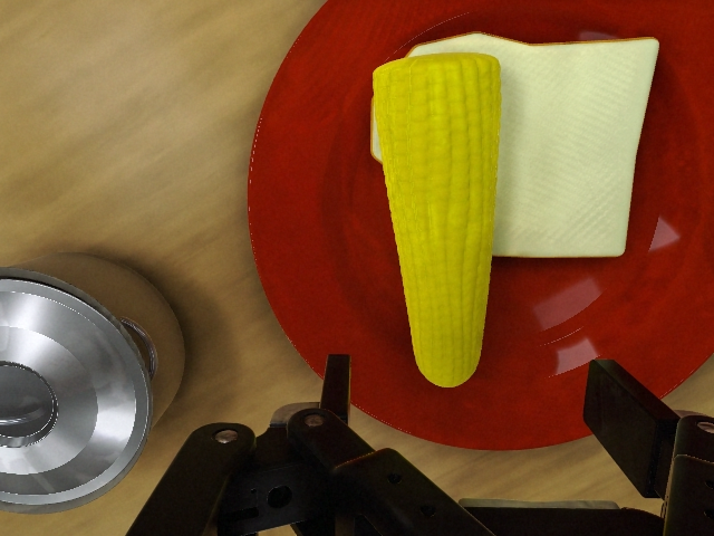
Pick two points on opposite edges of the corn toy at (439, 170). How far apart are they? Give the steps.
Real size: about 14.0 cm
Endpoints: (435, 53), (448, 387)
Size in the image = sqrt((448 - 435)^2 + (387 - 53)^2) = 334 px
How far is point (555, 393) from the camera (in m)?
0.271
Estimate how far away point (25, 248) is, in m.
0.276
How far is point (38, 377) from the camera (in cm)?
22.4
